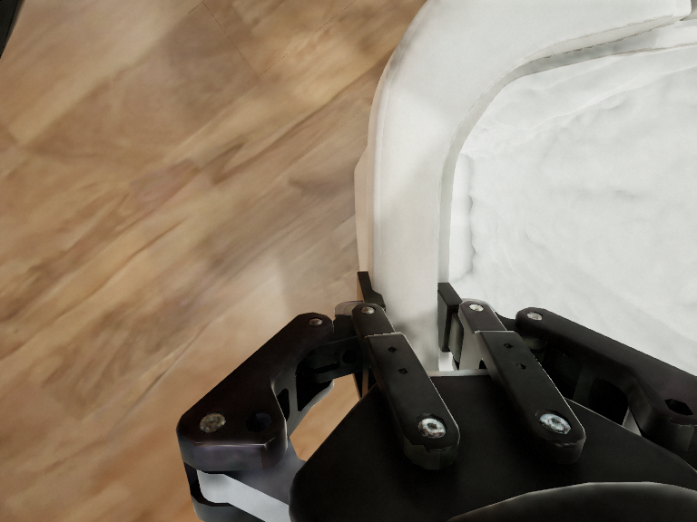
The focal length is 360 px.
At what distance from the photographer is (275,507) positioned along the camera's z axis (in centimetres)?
7.4

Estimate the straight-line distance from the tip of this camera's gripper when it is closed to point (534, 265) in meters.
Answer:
0.43

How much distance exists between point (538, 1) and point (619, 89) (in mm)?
230

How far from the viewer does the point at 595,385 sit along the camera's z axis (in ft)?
0.36

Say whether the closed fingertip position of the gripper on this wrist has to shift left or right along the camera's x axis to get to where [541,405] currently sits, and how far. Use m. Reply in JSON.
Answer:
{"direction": "right", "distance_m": 0.019}

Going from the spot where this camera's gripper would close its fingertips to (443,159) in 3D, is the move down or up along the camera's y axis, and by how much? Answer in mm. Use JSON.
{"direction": "up", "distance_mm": 52}

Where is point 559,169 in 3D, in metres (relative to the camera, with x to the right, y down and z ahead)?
(0.254, -0.111, 0.431)

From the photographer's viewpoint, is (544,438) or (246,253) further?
(246,253)

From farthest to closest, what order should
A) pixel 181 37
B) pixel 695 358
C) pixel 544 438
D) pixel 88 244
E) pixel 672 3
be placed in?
pixel 88 244 > pixel 181 37 > pixel 695 358 > pixel 672 3 > pixel 544 438

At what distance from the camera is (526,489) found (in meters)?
0.07

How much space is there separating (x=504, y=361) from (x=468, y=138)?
18.81 inches

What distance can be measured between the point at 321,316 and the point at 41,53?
0.84 m

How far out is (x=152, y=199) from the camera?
0.69 m

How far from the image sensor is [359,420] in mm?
84

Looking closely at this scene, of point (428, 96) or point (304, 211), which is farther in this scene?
point (304, 211)

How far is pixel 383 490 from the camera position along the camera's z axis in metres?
0.07

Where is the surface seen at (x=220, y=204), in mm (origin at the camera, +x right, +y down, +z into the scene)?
(-249, -111, 700)

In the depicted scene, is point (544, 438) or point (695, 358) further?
point (695, 358)

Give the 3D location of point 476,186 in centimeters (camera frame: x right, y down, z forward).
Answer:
(24.0, -14.1, 67.4)

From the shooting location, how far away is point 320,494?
67 mm

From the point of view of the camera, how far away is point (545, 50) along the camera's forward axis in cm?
12.5

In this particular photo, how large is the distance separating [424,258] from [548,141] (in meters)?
0.42

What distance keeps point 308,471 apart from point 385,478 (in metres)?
0.01

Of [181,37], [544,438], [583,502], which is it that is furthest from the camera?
[181,37]

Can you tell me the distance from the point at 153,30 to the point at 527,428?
0.82 m

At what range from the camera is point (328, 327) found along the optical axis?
0.12m

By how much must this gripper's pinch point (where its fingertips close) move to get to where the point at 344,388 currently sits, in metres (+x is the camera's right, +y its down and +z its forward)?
(-0.033, 0.264, 0.609)
